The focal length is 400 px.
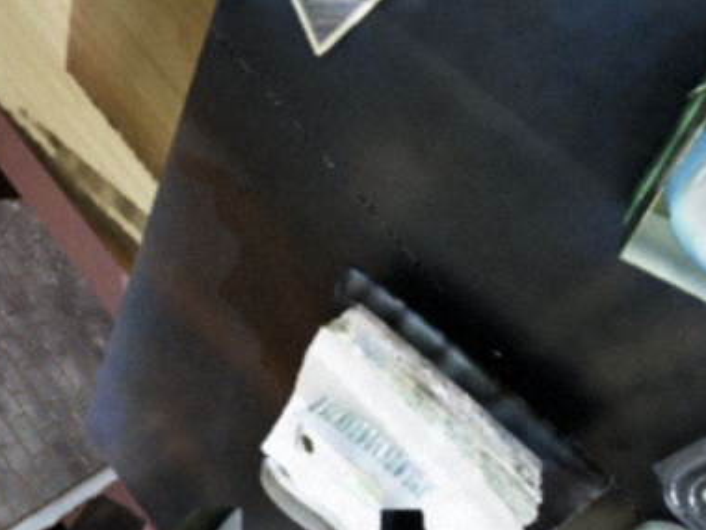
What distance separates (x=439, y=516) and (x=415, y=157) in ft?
0.783

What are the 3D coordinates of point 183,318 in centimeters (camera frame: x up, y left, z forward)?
(-6.9, 20.9, 52.2)

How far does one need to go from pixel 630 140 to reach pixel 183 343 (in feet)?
1.728

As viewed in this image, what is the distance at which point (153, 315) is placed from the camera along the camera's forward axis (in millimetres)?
564

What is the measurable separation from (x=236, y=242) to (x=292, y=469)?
22.0 centimetres

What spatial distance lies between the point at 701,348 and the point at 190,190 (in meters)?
0.444

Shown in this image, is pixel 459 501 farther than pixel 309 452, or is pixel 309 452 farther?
pixel 309 452

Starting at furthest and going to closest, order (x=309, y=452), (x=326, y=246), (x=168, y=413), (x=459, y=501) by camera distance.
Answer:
(x=168, y=413) > (x=326, y=246) > (x=309, y=452) > (x=459, y=501)

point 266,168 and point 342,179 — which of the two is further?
point 266,168

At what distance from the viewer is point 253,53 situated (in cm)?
33.4

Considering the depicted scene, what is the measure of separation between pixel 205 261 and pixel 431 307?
27.1 centimetres

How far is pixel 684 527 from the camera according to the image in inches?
9.24

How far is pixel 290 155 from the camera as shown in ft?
1.121

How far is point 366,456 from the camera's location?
23.8 centimetres

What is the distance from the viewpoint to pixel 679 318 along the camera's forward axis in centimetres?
20.8

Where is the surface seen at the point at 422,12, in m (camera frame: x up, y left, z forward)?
(0.152, -0.043, 0.248)

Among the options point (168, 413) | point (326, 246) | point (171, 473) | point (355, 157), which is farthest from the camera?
point (171, 473)

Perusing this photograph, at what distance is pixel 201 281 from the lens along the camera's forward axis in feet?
1.553

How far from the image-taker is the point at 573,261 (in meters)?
0.233

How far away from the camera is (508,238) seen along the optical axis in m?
0.254

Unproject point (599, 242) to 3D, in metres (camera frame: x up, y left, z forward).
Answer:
(0.013, -0.145, 0.222)

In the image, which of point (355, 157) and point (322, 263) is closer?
point (355, 157)

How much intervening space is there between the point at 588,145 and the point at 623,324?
4.25 inches
